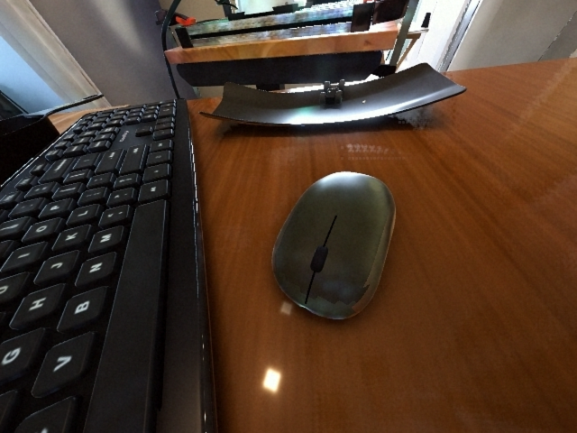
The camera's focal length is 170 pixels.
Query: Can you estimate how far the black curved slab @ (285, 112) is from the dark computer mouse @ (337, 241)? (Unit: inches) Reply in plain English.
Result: It's about 8.5 inches.
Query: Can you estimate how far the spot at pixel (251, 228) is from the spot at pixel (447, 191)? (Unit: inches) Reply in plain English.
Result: It's about 5.3 inches.
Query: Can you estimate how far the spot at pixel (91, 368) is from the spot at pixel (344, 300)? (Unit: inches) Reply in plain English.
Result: It's about 3.7 inches.
